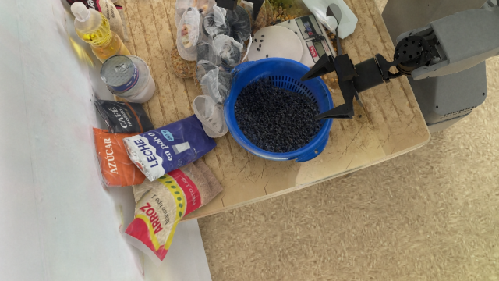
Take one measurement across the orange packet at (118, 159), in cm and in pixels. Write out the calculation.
Physical size ≈ 12.9 cm
Opposite edges: (117, 133), (121, 186)
Size in the image = √((121 - 117)² + (186 - 133)²) = 53 px
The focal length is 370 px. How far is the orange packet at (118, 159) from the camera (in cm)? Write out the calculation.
Depth = focal length × physical size / size in the image = 370 × 12.9 / 53 = 90.1 cm
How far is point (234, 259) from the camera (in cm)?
162.7
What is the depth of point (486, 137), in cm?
168.0
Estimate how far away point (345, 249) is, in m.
1.603
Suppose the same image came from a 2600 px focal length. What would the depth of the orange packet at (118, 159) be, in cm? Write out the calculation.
Depth = focal length × physical size / size in the image = 2600 × 12.9 / 53 = 632.8 cm
